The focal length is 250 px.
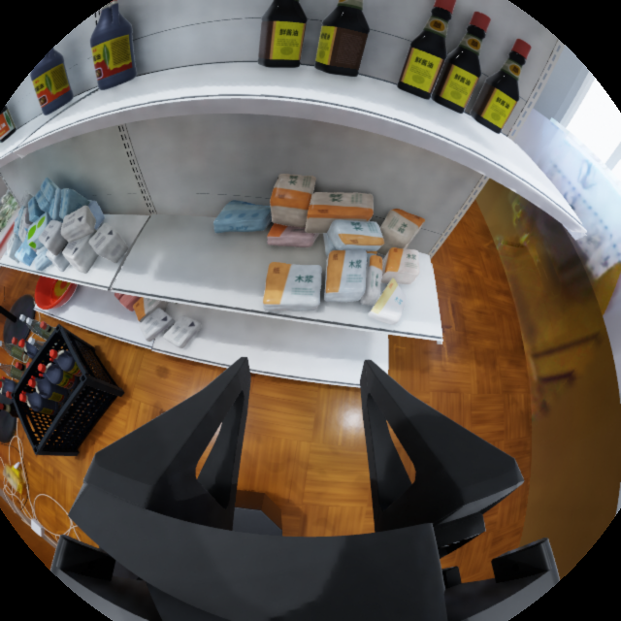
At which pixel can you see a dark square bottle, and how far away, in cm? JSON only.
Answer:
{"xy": [282, 30], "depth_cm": 20.2}

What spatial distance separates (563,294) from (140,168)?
1925mm

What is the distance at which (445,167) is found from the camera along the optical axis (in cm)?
45.8

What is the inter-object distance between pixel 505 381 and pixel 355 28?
1529 mm

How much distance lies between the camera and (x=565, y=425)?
0.715 metres

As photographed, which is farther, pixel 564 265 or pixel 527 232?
pixel 527 232

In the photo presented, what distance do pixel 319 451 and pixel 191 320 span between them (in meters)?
0.675

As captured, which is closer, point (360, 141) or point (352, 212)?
point (360, 141)

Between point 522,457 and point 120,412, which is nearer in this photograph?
point 120,412

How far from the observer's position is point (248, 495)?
0.662m

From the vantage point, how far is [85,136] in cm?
37.9

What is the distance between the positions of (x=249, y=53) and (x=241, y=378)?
1.756 feet

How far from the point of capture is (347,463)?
2.729ft

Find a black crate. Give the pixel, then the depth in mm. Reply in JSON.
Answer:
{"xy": [72, 407], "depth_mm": 571}

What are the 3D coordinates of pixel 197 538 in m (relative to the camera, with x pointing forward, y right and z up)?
(0.026, -0.018, -0.037)

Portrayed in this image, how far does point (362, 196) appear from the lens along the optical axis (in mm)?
559

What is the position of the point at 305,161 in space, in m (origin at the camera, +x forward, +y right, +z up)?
(0.508, -0.012, 0.338)

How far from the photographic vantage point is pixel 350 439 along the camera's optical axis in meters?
0.877

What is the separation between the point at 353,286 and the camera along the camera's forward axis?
0.570m
